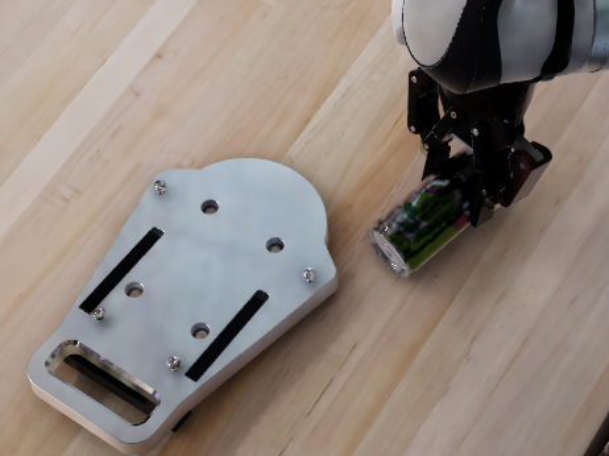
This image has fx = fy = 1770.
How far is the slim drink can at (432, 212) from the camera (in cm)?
143.8
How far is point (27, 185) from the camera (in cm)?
154.7
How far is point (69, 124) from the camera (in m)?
1.579
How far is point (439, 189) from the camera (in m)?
1.450
